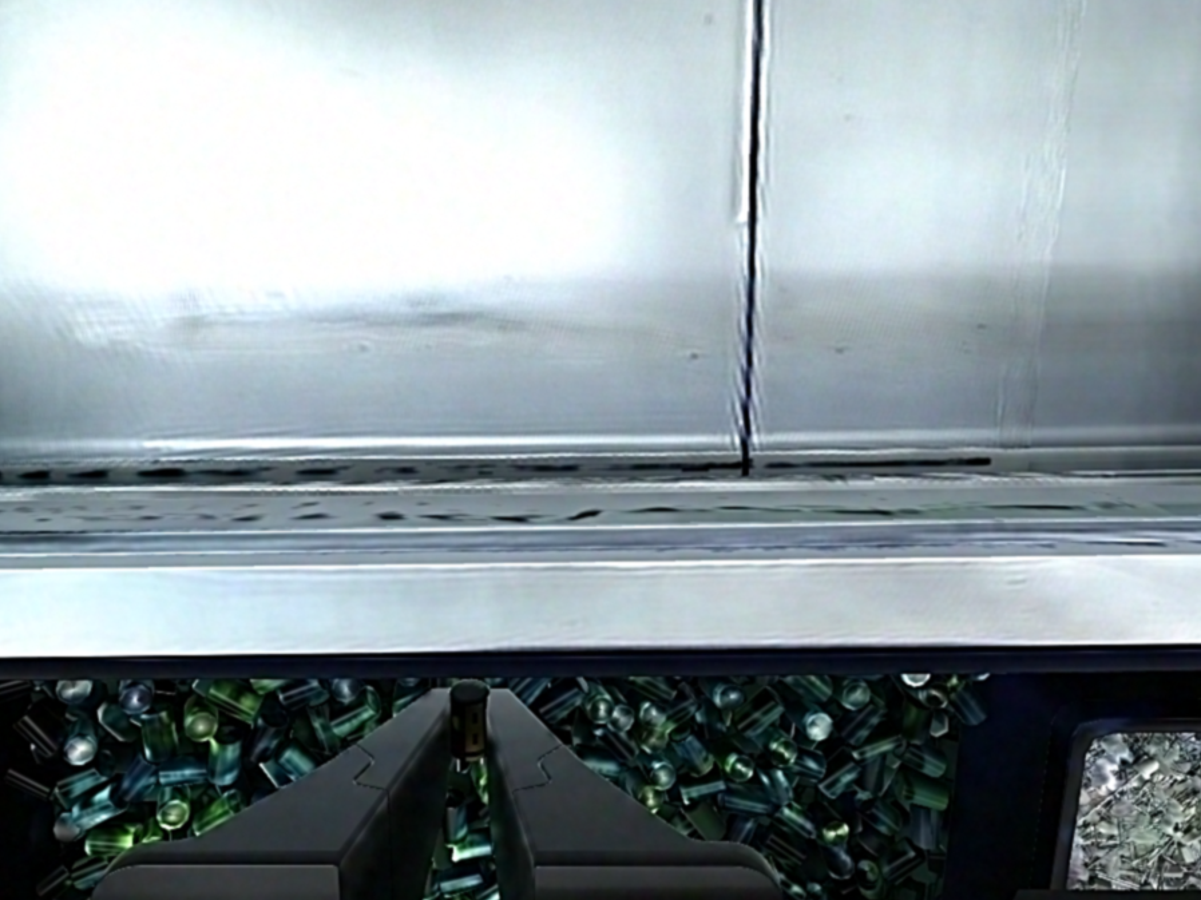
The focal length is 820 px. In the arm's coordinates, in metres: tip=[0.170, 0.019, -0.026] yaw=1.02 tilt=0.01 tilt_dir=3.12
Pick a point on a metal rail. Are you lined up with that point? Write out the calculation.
Metal rail: pixel (567, 581)
Where the gripper would land: (479, 651)
Offset right in the picture ≈ 0.020 m
Offset up in the picture ≈ 0.017 m
Picture right, in the arm's axes = (cos(yaw), sin(yaw)) = (cos(1.02), sin(1.02)) = (0.523, 0.852)
Picture up, in the arm's axes = (-sin(yaw), cos(yaw)) = (-0.852, 0.523)
Move = offset right × picture right + offset up × picture up = 0.020 × (0.523, 0.852) + 0.017 × (-0.852, 0.523) = (-0.004, 0.026) m
Target = tip + move = (0.170, 0.019) + (-0.004, 0.026) = (0.166, 0.045) m
Length of the move = √((-0.004)² + 0.026²) = 0.026 m
Lined up (within 0.02 m)? 0.026 ≥ 0.02, so no
